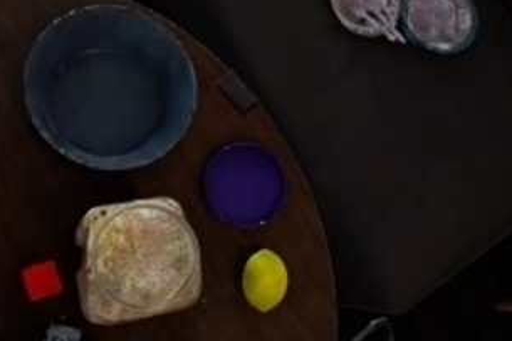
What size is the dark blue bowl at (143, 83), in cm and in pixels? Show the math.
Physical size ≈ 17.4 cm
Edge pixels: (23, 87), (195, 87)
Size in pixels = 195 - 23 = 172 px
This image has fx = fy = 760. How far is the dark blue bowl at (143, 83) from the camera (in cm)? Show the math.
Distance from the camera = focal length × physical size / size in pixels = 760 × 17.4 / 172 = 76.9 cm
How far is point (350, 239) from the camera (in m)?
1.586
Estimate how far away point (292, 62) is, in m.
1.628
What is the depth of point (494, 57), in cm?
175.2
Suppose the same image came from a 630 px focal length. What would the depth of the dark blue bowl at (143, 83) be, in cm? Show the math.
Distance from the camera = focal length × physical size / size in pixels = 630 × 17.4 / 172 = 63.7 cm
